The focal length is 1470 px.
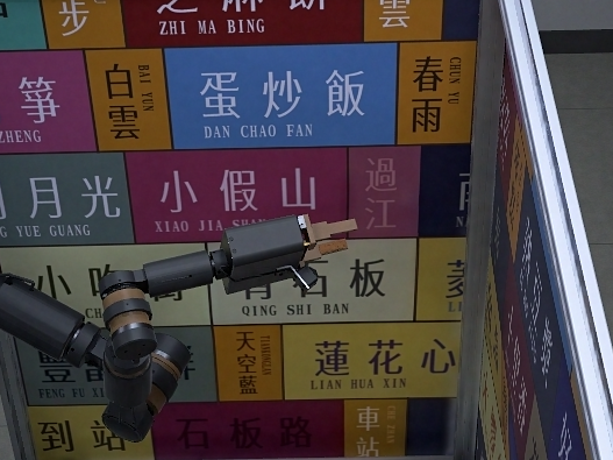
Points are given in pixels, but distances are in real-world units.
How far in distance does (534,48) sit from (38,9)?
65.0 centimetres

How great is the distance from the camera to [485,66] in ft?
6.17

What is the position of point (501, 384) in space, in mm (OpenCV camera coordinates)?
(263, 208, 1984)

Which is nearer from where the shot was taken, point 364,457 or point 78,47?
point 78,47

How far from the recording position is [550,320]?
1.53 metres

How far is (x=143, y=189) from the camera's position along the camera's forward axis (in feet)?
6.71

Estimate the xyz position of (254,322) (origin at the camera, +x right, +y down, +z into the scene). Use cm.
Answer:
(-7.9, 13.8, 221.3)

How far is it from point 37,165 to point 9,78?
0.481 feet

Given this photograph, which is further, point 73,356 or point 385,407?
point 385,407

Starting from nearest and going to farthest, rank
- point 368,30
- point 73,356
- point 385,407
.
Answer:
1. point 368,30
2. point 73,356
3. point 385,407

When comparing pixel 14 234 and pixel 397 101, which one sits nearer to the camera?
pixel 397 101

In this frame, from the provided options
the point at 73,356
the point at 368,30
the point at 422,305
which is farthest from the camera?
the point at 422,305

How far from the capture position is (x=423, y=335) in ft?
7.34

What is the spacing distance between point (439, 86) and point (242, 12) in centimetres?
28.0

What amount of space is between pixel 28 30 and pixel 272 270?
1.463 ft

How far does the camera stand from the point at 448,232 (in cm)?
210.0

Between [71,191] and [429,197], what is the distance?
1.641ft

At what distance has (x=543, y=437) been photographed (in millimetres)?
1588

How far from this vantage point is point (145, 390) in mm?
1874

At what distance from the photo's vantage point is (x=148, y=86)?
6.336ft

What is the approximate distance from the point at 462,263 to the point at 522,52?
0.62 m

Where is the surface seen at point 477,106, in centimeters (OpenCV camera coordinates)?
(22.3, -16.1, 192.0)

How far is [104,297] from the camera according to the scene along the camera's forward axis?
5.716 ft
